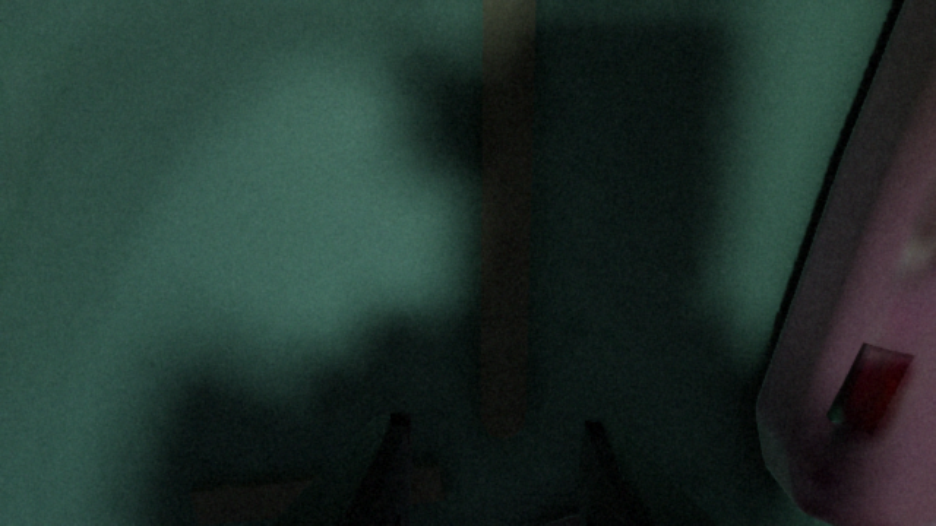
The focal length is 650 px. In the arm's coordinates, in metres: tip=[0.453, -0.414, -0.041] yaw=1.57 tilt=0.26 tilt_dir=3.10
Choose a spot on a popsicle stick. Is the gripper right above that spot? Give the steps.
Popsicle stick: at (503, 164)
Where the gripper would land: (494, 352)
Error right in the image ≈ 0.002 m
Error up in the image ≈ 0.039 m
Image right, in the arm's axes = (cos(yaw), sin(yaw)) = (cos(1.57), sin(1.57)) = (0.001, 1.000)
Image up, in the arm's axes = (-sin(yaw), cos(yaw)) = (-1.000, 0.001)
Move = error right × image right + error up × image up = 0.002 × (0.001, 1.000) + 0.039 × (-1.000, 0.001) = (-0.039, 0.002) m
Target = tip + move = (0.453, -0.414) + (-0.039, 0.002) = (0.414, -0.412) m
Distance to move = √((-0.039)² + 0.002²) = 0.039 m
Lined up (within 0.02 m)? 0.039 ≥ 0.02, so no
